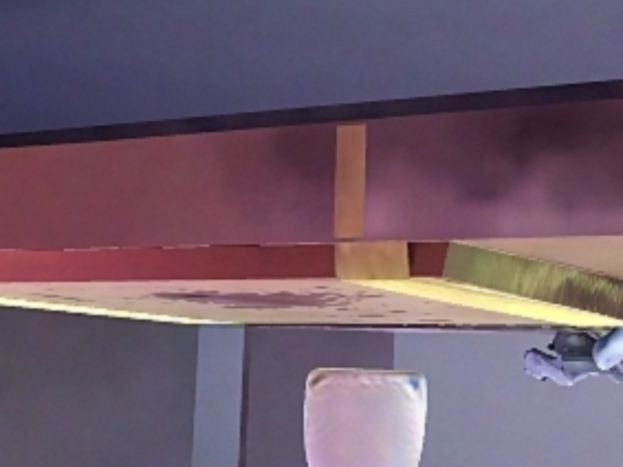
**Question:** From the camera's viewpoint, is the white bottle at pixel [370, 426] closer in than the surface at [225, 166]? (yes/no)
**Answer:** No

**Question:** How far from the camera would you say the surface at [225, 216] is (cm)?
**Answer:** Approximately 21.8 cm.

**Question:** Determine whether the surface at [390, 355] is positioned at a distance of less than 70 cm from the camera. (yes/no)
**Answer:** No

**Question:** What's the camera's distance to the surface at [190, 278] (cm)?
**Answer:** That's 22.2 cm.

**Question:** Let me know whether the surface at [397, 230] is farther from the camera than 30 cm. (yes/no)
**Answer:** No

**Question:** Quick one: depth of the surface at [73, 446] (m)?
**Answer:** It's roughly 0.531 m from the lens.

